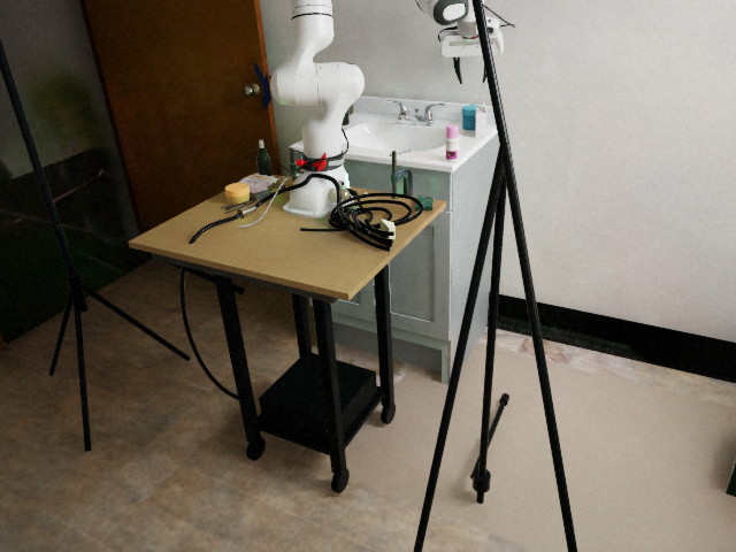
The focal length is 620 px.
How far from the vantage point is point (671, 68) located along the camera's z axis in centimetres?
193.5

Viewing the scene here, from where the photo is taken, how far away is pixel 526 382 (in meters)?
2.35

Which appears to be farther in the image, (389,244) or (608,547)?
(608,547)

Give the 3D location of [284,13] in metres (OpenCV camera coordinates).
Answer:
(-0.332, -1.046, 2.476)

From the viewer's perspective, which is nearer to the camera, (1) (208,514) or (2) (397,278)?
(1) (208,514)

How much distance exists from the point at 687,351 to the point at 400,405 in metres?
1.09

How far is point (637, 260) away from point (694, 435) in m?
0.63

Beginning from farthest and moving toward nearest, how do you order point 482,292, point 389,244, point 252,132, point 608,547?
1. point 252,132
2. point 482,292
3. point 608,547
4. point 389,244

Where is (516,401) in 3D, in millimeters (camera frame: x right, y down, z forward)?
(541, 458, 2262)

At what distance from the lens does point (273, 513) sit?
1886 mm

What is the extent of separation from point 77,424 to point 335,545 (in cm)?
111.6

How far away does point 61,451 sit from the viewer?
216.6 cm

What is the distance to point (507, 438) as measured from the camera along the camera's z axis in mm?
2105

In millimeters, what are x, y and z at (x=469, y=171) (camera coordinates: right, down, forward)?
(340, -348, 2079)

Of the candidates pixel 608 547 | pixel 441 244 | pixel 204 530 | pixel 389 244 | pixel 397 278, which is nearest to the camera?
pixel 389 244

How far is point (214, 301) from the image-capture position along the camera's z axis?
9.820ft

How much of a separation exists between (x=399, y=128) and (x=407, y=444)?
1.15 m

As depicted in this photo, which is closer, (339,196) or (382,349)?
(339,196)

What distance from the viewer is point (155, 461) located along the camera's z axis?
209.9 centimetres

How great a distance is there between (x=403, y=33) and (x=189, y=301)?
1591 millimetres

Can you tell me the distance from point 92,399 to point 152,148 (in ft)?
4.26

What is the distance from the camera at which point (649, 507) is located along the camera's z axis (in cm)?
183.2

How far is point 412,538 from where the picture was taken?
70.19 inches
